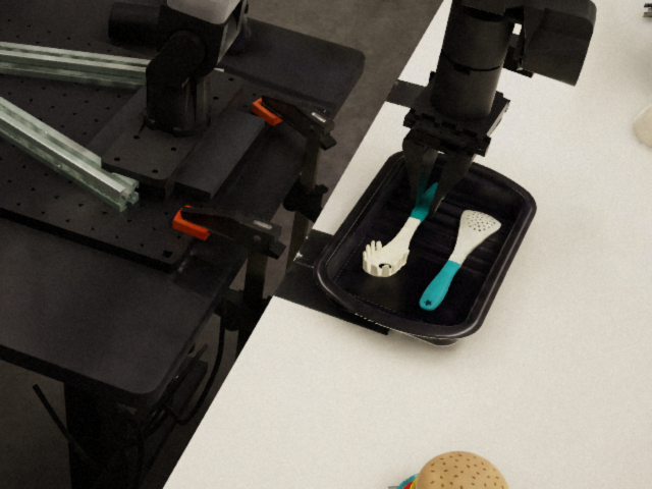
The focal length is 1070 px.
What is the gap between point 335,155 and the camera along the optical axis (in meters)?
2.406

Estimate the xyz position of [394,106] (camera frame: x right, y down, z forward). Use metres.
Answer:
(0.076, -0.152, 1.179)

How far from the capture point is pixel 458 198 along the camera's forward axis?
1.066 metres

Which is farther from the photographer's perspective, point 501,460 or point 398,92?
point 398,92

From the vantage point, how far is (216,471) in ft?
2.598

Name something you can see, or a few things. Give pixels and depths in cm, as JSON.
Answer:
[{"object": "pasta spoon", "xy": [384, 256], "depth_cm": 97.0}, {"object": "slotted utensil", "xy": [485, 222], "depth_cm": 102.7}]

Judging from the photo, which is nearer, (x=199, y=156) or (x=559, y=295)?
(x=559, y=295)

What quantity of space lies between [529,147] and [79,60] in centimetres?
49.2

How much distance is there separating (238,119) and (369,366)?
0.360m

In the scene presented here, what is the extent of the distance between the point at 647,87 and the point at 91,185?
2.182ft

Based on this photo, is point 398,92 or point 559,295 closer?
point 559,295

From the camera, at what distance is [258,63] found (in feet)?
4.141

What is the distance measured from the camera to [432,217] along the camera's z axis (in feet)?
3.399

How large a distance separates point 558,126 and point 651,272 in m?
0.236

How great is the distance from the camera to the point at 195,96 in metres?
1.040

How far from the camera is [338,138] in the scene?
245.7cm

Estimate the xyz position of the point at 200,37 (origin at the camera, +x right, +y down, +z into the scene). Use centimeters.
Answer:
(-11.5, -19.0, 97.9)

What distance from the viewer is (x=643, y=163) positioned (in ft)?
3.772
